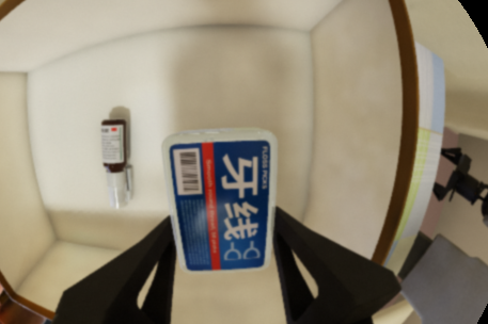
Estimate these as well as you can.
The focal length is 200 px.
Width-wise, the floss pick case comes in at 5.4 centimetres.
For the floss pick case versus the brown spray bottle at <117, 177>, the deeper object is the brown spray bottle.
